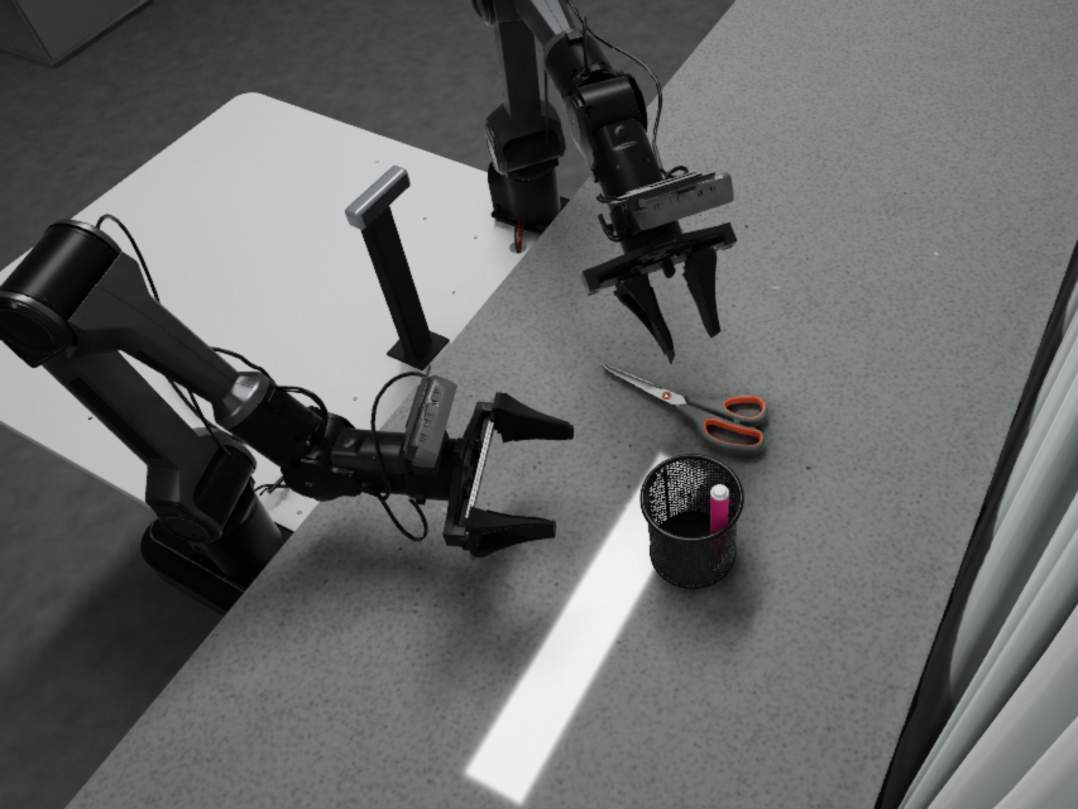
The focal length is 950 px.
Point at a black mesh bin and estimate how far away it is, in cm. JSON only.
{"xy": [691, 547], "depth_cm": 83.6}
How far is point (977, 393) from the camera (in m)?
1.02
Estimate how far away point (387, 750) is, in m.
0.82
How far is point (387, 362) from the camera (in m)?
1.24
